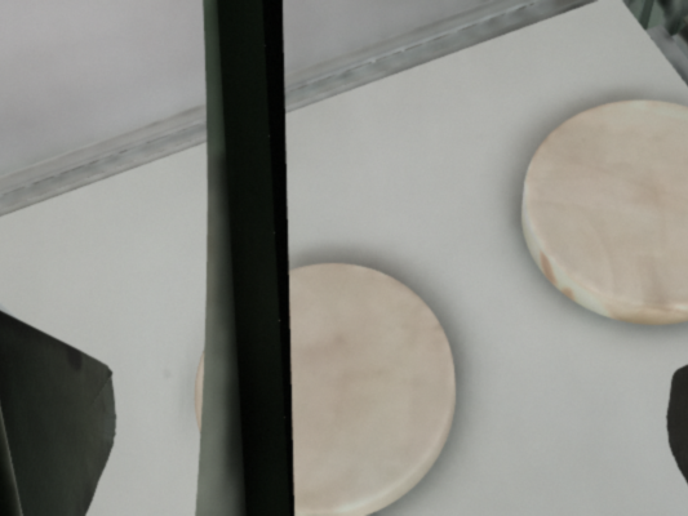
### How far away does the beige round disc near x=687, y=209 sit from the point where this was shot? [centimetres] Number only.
26.9

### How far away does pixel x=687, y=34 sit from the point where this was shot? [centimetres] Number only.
39.1

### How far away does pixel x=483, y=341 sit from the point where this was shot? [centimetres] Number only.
27.4

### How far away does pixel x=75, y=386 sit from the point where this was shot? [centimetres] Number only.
10.8

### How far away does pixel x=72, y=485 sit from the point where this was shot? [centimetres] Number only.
10.6

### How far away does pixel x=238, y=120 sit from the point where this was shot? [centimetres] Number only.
2.0

